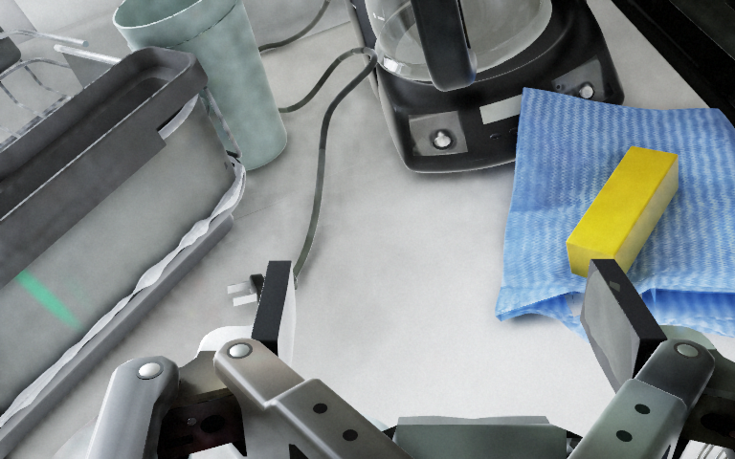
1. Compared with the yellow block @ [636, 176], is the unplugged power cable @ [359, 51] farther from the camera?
yes
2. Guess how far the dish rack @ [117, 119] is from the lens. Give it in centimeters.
about 41.7 centimeters
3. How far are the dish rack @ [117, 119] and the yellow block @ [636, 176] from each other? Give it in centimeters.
about 32.3 centimeters
